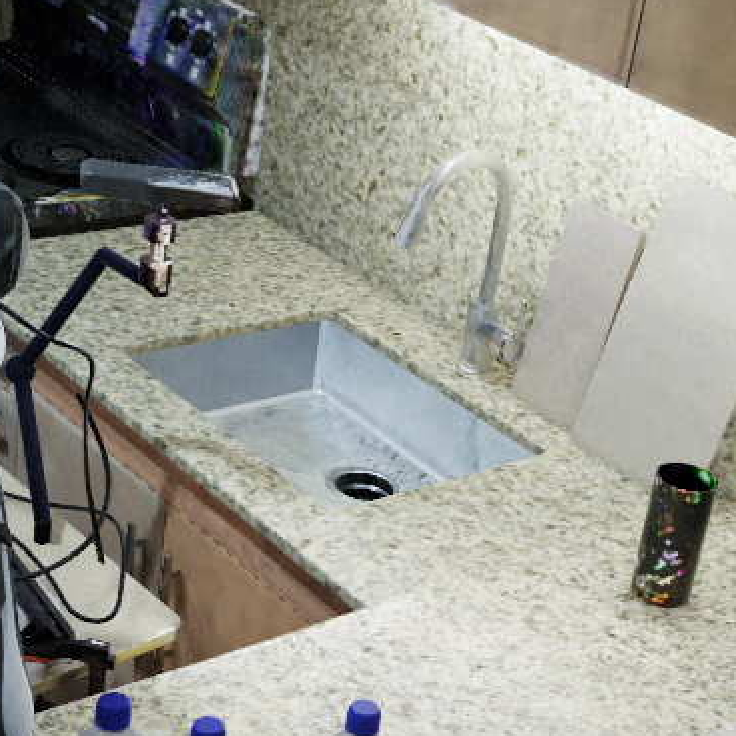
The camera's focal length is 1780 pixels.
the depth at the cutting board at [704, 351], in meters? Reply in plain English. About 2.32 m.
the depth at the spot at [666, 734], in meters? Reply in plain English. About 1.88 m.
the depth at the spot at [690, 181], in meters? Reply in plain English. About 2.33 m.
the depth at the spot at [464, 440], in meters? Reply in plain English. About 2.60 m.
